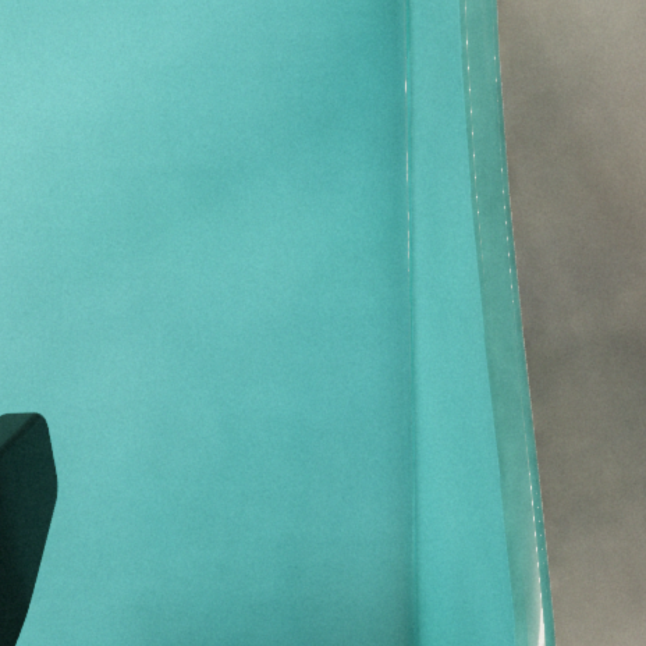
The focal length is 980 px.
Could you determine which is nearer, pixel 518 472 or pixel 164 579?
pixel 518 472

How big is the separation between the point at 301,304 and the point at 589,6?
0.081 m

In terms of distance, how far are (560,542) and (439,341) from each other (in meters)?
0.065

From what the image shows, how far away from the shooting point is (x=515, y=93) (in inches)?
7.52

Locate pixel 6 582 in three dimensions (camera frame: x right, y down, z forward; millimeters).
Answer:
(-30, 25, 95)

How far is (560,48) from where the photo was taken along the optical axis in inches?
7.51

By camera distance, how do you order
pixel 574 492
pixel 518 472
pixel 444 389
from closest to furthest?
pixel 518 472, pixel 444 389, pixel 574 492

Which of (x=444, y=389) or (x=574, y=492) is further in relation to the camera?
(x=574, y=492)

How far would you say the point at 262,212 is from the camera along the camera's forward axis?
0.635 ft

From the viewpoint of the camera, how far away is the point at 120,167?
7.78 inches

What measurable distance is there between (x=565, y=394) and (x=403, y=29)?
7.8cm

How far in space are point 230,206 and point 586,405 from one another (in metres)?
0.079

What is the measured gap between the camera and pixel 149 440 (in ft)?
0.632

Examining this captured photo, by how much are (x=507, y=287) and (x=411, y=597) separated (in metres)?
0.105

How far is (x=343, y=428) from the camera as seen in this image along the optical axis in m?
0.188

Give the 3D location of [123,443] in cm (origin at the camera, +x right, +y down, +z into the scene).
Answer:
(-3.9, 2.3, 19.3)

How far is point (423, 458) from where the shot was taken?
170 mm

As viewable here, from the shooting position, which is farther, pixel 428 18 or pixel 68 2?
pixel 68 2

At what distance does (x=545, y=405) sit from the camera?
7.30 inches

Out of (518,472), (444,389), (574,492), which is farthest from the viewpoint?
(574,492)

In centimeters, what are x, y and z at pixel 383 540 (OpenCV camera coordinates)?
(1.1, 4.1, 18.6)

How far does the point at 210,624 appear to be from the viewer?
0.188 m

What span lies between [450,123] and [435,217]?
1.07 inches
